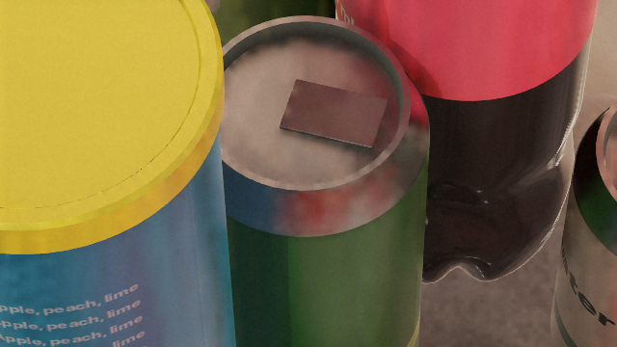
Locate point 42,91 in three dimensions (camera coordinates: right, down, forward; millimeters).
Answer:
(-49, -15, 430)

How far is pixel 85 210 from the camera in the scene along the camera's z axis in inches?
16.32

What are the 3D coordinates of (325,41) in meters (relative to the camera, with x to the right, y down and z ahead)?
(0.004, -0.031, 0.539)

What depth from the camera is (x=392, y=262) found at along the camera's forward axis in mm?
545

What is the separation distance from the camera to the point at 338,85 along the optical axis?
1.744ft

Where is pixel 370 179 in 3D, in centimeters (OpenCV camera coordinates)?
(1.4, 0.1, 51.8)

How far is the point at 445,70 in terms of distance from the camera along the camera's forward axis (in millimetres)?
540

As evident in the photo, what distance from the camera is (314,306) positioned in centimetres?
54.5

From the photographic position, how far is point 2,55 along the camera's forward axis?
43.4 cm

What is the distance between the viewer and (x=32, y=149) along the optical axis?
0.423m

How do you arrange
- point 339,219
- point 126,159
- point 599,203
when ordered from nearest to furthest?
point 126,159
point 339,219
point 599,203

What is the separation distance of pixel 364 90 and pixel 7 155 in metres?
0.129

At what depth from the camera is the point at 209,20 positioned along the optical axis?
43.8 centimetres

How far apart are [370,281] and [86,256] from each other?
130 millimetres

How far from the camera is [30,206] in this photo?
0.416m

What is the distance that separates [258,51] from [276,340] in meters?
0.072

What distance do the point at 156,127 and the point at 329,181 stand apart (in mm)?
94

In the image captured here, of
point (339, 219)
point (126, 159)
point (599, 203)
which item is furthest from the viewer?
point (599, 203)

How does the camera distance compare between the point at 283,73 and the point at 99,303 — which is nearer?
the point at 99,303

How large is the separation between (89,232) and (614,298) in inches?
7.36

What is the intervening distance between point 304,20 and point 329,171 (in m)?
0.040

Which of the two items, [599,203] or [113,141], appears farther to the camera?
[599,203]

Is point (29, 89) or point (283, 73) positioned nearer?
point (29, 89)
